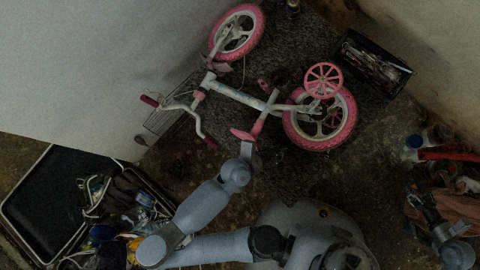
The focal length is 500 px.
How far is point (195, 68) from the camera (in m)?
2.417
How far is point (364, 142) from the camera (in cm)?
274.4
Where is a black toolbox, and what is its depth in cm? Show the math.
Location: (355, 37)
Endpoints: (336, 40), (403, 87)
Size in the image = √((403 - 336)² + (87 - 40)²) = 82 px
Physical size ≈ 31.9 cm
Depth = focal length · physical size / size in the image = 500 · 31.9 / 82 = 194.5 cm
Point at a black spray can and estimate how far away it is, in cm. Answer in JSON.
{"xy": [292, 10], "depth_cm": 196.2}
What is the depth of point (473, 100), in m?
2.183
